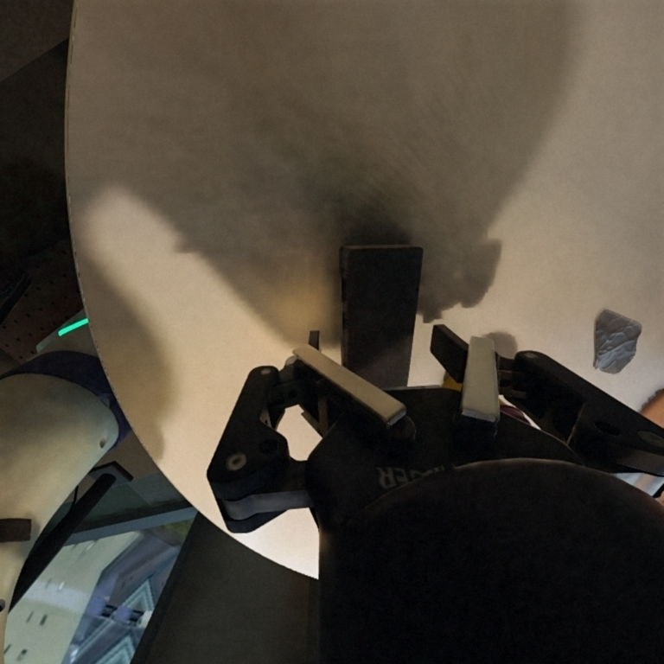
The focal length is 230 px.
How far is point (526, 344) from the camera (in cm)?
20.2
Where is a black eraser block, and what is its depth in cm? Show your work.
Pixel: (392, 318)
Endpoints: (340, 316), (415, 316)
Apparent size = 415 - 340 = 75 px
True size ≈ 5.1 cm
Distance from the camera = focal length · true size / apparent size = 230 · 5.1 / 75 = 15.6 cm
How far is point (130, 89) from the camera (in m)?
0.128
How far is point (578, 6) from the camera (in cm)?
12.1
